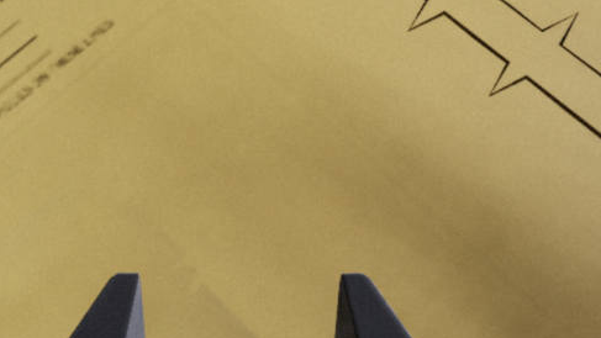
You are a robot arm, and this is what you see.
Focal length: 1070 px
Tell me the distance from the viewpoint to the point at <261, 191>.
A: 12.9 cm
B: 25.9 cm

B

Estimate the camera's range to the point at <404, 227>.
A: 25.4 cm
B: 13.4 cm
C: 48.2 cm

A

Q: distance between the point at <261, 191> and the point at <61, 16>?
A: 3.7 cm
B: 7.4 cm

B

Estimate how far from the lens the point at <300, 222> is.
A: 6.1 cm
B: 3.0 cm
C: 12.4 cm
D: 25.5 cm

D

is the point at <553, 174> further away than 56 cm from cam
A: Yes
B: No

B

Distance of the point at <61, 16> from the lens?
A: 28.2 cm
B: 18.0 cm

A

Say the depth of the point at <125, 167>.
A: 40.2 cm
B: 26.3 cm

B

